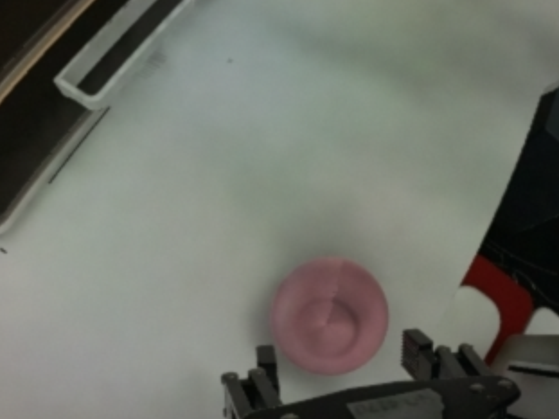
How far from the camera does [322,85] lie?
0.304 meters

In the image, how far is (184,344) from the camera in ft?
0.842

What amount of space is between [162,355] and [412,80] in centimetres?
26.0

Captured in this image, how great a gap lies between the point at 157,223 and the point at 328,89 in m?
0.152

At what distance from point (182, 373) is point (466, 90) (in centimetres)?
28.5

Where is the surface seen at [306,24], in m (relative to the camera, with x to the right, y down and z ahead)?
(0.023, -0.143, 0.318)

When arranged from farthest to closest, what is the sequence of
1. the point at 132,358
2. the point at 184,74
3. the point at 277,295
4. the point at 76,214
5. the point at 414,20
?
the point at 414,20 > the point at 184,74 > the point at 76,214 > the point at 132,358 > the point at 277,295

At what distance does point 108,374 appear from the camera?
0.249 m

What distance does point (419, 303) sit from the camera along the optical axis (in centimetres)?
26.9

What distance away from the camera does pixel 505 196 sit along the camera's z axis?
928 millimetres

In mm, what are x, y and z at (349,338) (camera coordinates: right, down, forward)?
(38, 68, 222)

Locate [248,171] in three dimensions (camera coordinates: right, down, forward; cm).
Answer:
(-2.0, -2.5, 28.6)

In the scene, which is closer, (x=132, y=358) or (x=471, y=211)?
(x=132, y=358)

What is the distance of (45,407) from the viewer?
0.787ft

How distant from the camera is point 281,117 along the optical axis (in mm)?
296

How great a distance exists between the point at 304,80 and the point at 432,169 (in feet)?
0.363

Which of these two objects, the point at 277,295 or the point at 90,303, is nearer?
the point at 277,295

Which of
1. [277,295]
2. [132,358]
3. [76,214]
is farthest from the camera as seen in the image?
[76,214]

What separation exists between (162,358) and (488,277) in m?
0.645

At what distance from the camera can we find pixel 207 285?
266 mm

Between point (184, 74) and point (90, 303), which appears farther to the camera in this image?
point (184, 74)

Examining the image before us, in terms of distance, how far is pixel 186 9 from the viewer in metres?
0.247

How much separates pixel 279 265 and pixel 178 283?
6.4cm
